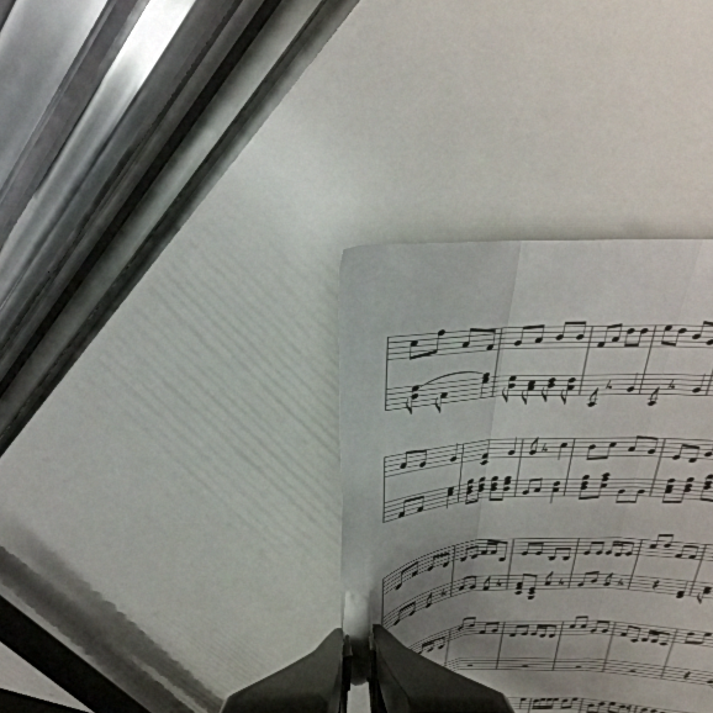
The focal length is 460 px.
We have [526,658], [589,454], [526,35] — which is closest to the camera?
[526,35]

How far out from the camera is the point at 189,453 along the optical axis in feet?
0.608

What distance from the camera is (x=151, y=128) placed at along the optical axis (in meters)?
0.153

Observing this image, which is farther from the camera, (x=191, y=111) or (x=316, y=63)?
(x=191, y=111)

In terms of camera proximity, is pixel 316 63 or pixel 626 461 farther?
pixel 626 461

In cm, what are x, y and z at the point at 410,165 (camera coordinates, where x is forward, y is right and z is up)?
(14.1, 1.6, 5.8)

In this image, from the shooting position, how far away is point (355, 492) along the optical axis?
14.2 cm

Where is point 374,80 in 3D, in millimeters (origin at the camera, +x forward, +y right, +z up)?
(136, 5, 81)

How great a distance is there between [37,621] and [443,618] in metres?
0.210

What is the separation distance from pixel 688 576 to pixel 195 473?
196 millimetres

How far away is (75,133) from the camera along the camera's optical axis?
13.8 centimetres

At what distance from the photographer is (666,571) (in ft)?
0.563

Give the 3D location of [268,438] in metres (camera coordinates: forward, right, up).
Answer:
(0.178, -0.035, -0.033)

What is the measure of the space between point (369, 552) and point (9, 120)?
0.175 meters

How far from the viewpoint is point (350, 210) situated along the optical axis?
0.484ft

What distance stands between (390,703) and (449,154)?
143 mm

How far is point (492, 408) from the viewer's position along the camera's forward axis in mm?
150

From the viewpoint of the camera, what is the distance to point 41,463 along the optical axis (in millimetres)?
198

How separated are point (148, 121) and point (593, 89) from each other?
139mm

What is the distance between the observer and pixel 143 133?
158 millimetres

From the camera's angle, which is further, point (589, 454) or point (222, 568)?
point (222, 568)

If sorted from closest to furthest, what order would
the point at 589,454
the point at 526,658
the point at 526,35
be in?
the point at 526,35, the point at 589,454, the point at 526,658

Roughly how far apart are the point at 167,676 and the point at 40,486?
0.392 feet
